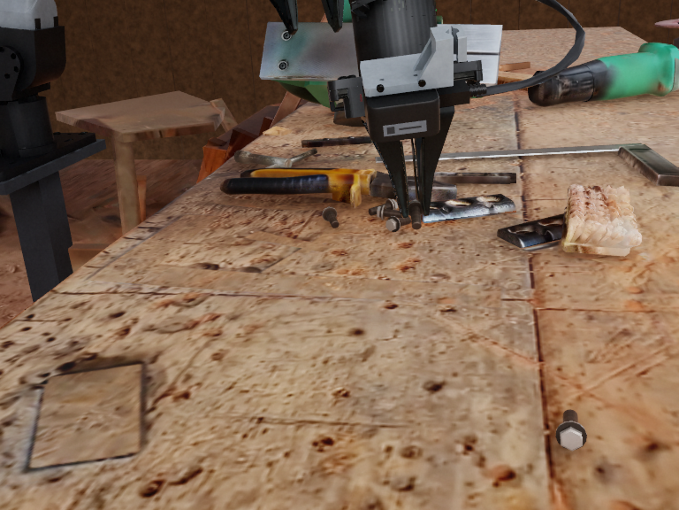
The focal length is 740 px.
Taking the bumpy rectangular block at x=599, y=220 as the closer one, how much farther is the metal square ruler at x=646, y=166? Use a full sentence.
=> The depth gap between the bumpy rectangular block at x=599, y=220 and the farther metal square ruler at x=646, y=166 is 18.0 cm.
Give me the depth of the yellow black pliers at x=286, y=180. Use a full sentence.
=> The yellow black pliers at x=286, y=180 sit 69.3 cm from the camera.
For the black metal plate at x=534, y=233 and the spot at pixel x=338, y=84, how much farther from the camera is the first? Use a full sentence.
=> Along the optical axis, the black metal plate at x=534, y=233 is offset behind the spot at pixel x=338, y=84 by 9.4 cm.
